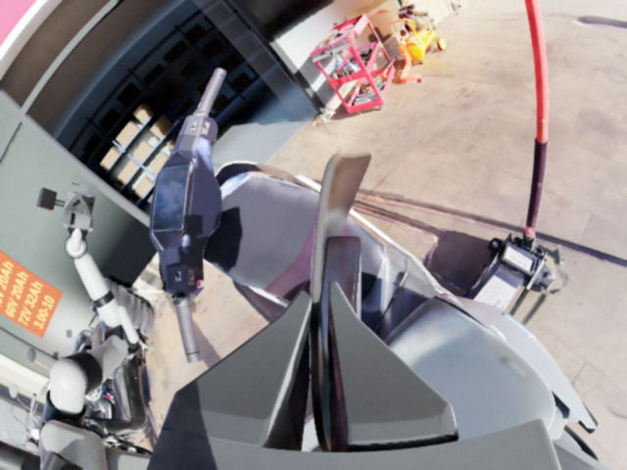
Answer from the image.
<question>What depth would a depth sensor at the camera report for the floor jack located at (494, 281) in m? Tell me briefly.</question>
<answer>The camera is separated from the floor jack located at (494, 281) by 0.911 m.</answer>
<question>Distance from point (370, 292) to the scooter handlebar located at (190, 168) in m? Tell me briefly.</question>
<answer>The distance separating the scooter handlebar located at (190, 168) and point (370, 292) is roughly 0.732 m.</answer>
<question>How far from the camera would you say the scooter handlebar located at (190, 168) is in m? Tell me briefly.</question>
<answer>The depth of the scooter handlebar located at (190, 168) is 0.589 m.</answer>
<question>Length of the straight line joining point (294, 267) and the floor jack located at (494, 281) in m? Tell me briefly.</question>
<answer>From point (294, 267) to the floor jack located at (494, 281) it is 0.749 m.</answer>
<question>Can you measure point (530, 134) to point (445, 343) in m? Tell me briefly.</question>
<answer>A straight line from point (530, 134) to point (445, 343) would be 1.580 m long.</answer>
